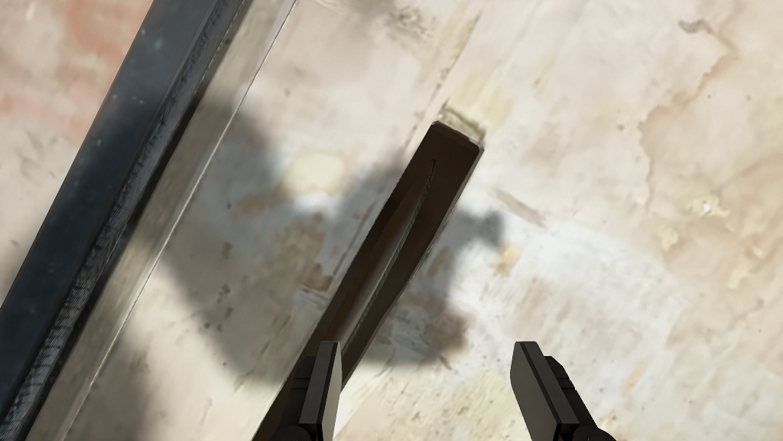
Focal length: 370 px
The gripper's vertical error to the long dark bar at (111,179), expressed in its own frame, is 3.7 cm up.
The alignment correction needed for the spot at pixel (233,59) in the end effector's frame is 12.2 cm to the left and 10.8 cm up.
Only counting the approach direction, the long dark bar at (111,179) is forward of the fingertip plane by 11.8 cm.
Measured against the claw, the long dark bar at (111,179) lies left.
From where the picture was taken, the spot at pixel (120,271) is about 27.2 cm away.
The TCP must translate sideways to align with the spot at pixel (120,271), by 21.1 cm to the left.
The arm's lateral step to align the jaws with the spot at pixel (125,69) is 17.8 cm to the left.
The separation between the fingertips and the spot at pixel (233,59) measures 23.3 cm.
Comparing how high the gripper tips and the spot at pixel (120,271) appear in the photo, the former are lower.
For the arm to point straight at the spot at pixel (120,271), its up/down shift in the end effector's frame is 3.4 cm down.
